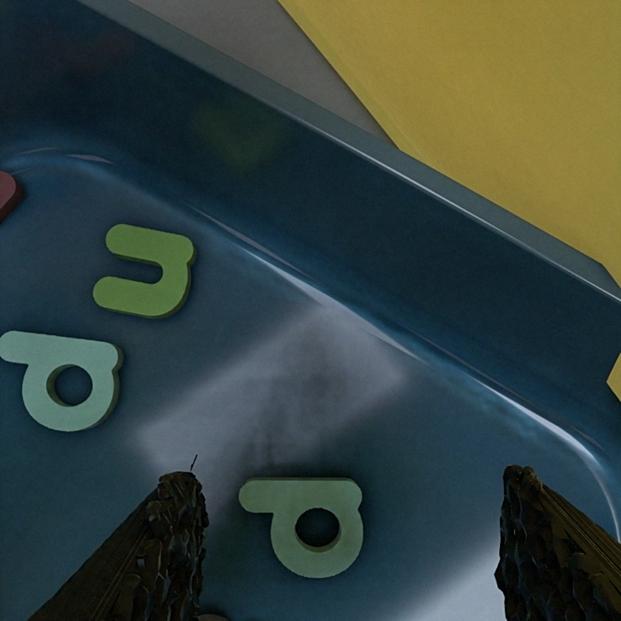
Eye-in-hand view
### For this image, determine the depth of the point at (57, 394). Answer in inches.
7 inches

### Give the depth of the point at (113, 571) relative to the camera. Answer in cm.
7 centimetres

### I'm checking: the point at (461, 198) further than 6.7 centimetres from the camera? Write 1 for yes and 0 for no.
1

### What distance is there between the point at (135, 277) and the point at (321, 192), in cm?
7 centimetres

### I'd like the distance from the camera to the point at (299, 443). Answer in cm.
17 centimetres

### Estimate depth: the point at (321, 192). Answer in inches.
6 inches

